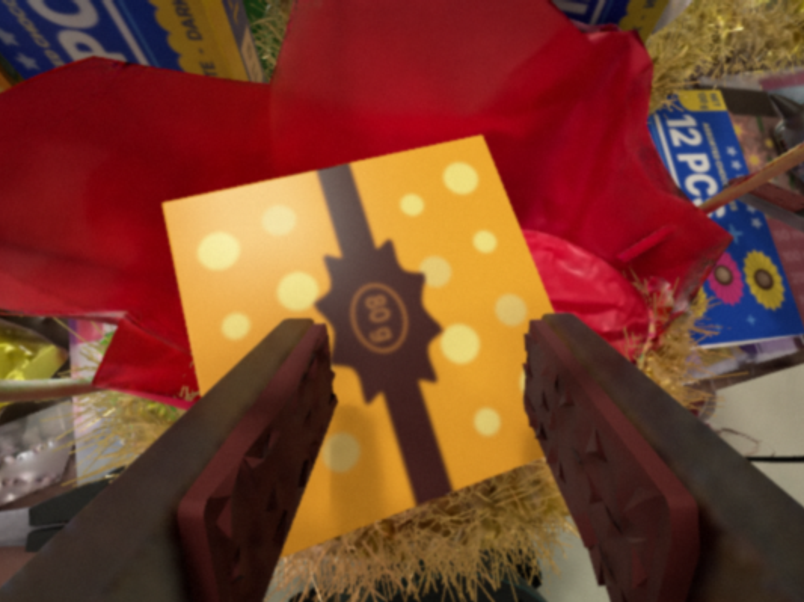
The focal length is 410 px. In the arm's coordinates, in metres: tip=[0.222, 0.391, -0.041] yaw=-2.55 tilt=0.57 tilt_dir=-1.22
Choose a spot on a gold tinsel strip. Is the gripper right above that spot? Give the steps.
Gold tinsel strip: at (487, 507)
Where the gripper would land: (411, 376)
Offset right in the picture ≈ 0.044 m
Offset up in the picture ≈ -0.050 m
Picture right, in the arm's axes = (cos(yaw), sin(yaw)) = (cos(-2.55), sin(-2.55)) = (-0.830, -0.558)
Picture up, in the arm's axes = (-sin(yaw), cos(yaw)) = (0.558, -0.830)
Move = offset right * picture right + offset up * picture up = 0.044 * (-0.830, -0.558) + (-0.050) * (0.558, -0.830) = (-0.064, 0.017) m
Target = tip + move = (0.222, 0.391) + (-0.064, 0.017) = (0.158, 0.408) m
Length of the move = sqrt((-0.064)^2 + 0.017^2) = 0.066 m
Lined up (within 0.02 m)? 0.066 >= 0.02, so no
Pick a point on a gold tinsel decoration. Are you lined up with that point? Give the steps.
Gold tinsel decoration: at (756, 43)
Where the gripper would land: (411, 376)
Offset right in the picture ≈ 0.268 m
Offset up in the picture ≈ 0.245 m
Picture right, in the arm's axes = (cos(yaw), sin(yaw)) = (cos(-2.55), sin(-2.55)) = (-0.830, -0.558)
Picture up, in the arm's axes = (-sin(yaw), cos(yaw)) = (0.558, -0.830)
Move = offset right * picture right + offset up * picture up = 0.268 * (-0.830, -0.558) + 0.245 * (0.558, -0.830) = (-0.086, -0.353) m
Target = tip + move = (0.222, 0.391) + (-0.086, -0.353) = (0.136, 0.038) m
Length of the move = sqrt((-0.086)^2 + (-0.353)^2) = 0.363 m
Lined up (within 0.02 m)? 0.363 >= 0.02, so no
